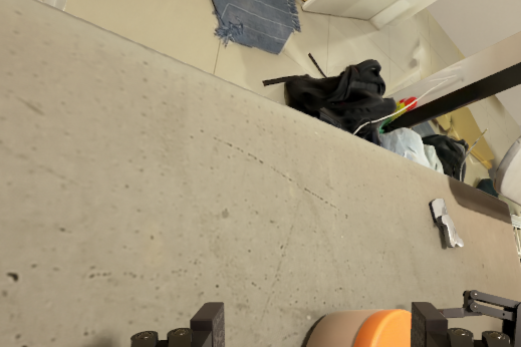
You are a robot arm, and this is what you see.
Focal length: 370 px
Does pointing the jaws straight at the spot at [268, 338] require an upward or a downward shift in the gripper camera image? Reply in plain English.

Down, in its own frame.

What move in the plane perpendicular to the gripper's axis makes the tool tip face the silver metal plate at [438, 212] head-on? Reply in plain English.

Move 16.1 cm right and 0.5 cm up to align with the silver metal plate.

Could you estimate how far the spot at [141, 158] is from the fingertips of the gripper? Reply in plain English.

14.6 cm.

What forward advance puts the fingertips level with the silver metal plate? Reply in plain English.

33.2 cm more.

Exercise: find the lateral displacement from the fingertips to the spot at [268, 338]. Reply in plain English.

Around 3.0 cm left.

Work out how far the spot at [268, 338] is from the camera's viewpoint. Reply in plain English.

25.1 cm from the camera.

